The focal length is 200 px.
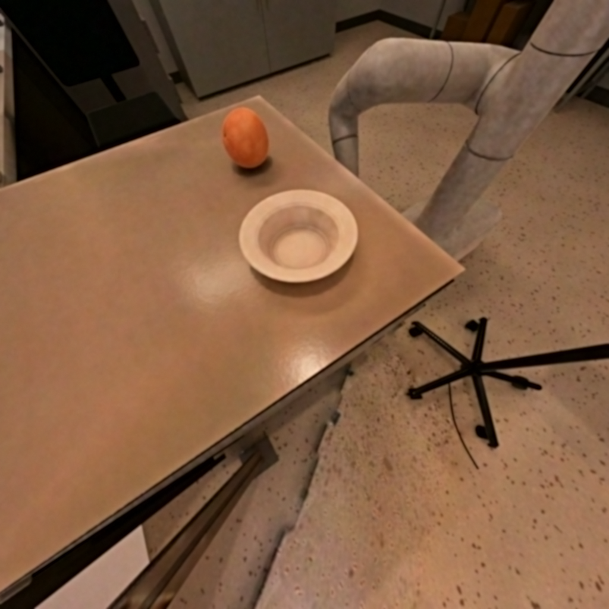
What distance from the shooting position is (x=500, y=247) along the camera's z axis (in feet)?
4.131

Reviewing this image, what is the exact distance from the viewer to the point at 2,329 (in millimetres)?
264

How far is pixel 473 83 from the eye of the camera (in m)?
0.564

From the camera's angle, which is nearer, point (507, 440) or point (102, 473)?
point (102, 473)

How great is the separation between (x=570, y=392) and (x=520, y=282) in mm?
590

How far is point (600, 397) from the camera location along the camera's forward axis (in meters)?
0.912

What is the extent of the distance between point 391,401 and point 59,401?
1059mm

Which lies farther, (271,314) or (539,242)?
(539,242)

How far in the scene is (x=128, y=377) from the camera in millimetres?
233

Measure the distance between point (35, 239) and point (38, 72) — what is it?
5.458 ft

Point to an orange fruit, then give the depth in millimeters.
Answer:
(244, 140), 316 millimeters

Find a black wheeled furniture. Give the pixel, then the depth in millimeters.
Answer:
(467,366), 877 millimeters

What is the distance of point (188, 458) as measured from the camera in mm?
199

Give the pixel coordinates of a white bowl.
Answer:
(300, 246)

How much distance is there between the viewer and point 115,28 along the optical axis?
3.321ft

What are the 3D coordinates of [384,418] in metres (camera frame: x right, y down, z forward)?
(0.371, 0.531, 0.914)

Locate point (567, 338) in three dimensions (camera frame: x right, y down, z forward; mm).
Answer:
(1364, 177, 1022)

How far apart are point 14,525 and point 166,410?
0.152 meters

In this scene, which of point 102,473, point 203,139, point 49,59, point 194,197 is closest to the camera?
point 102,473

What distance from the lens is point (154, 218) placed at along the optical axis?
33.5cm
